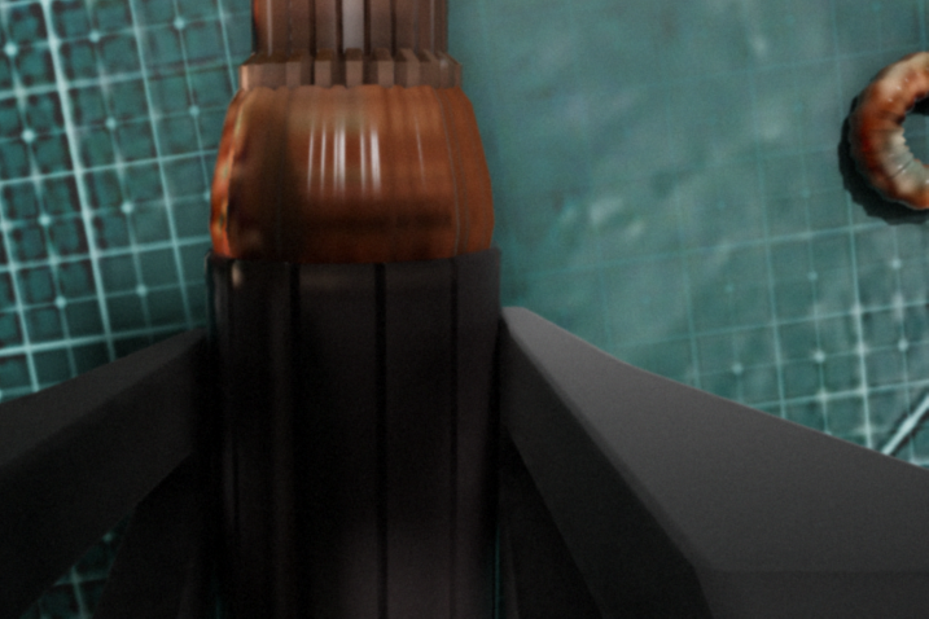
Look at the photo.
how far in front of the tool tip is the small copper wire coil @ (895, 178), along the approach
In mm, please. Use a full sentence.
Ignoring sideways offset, the small copper wire coil @ (895, 178) is ahead of the fingertips along the gripper's axis by 13 mm.
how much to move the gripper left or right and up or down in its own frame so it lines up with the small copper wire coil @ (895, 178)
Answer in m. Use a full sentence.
To line the gripper up with the small copper wire coil @ (895, 178) in its own frame, it should move 0.059 m to the right and 0.017 m up.
